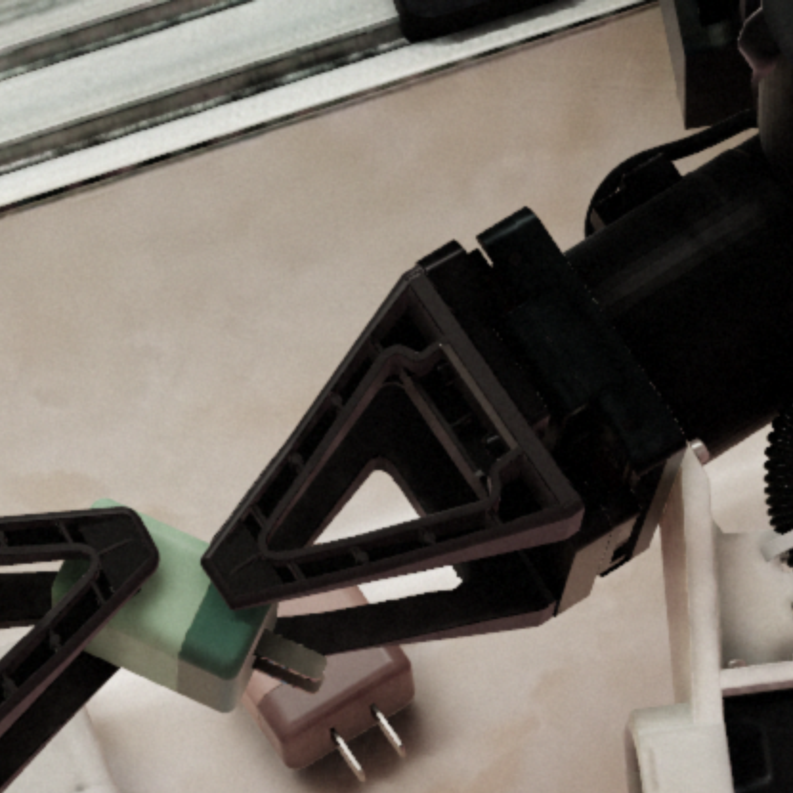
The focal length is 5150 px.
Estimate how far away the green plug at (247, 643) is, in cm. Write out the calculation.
Physical span ≈ 4.6 cm
Endpoints: (137, 593), (324, 678)
Span in pixels = sqrt((324 - 137)^2 + (678 - 593)^2) = 205 px
Depth = focal length * physical span / span in pixels = 5150 * 4.6 / 205 = 115.6 cm
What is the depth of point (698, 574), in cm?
113.8
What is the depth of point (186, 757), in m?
1.386
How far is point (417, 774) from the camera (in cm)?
137.8
